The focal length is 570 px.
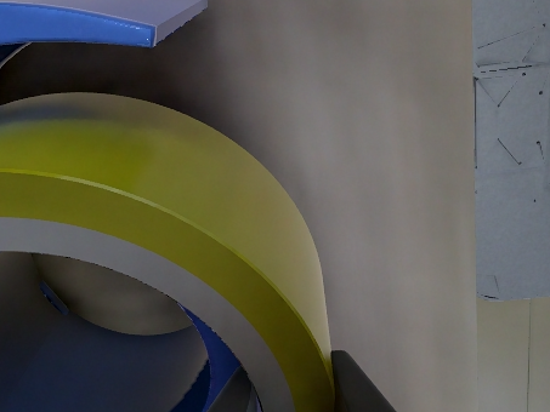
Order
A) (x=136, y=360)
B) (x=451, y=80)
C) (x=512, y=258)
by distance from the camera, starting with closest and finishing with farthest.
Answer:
(x=451, y=80)
(x=136, y=360)
(x=512, y=258)

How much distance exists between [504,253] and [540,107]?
193 mm

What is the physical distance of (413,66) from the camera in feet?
0.45

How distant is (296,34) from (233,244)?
0.07m

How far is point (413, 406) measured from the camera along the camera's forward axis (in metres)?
0.18

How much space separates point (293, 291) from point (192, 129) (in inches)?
1.59

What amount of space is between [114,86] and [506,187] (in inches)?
25.02

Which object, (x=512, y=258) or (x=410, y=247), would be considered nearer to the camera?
(x=410, y=247)

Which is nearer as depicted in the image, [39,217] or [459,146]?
[39,217]

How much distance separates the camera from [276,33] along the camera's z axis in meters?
0.14

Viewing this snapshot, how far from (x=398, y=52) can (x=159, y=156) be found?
0.228ft

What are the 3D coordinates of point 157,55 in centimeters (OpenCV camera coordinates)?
(-2.8, -3.7, 13.9)

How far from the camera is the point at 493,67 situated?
2.067 ft

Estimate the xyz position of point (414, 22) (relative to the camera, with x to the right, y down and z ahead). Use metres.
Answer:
(0.033, -0.043, 0.134)

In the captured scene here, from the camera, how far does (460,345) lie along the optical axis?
0.17 meters

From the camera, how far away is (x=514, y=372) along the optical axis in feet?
3.64

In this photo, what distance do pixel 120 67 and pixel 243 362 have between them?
8.2 cm

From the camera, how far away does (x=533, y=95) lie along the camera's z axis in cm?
64.1

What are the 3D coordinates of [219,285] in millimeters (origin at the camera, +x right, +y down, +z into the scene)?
(-9, 12, 89)

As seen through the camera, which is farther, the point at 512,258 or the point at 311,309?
the point at 512,258

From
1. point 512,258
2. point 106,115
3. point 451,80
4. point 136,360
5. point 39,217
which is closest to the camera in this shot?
point 39,217

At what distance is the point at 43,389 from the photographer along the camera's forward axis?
0.477ft

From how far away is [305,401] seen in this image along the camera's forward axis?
9.9cm
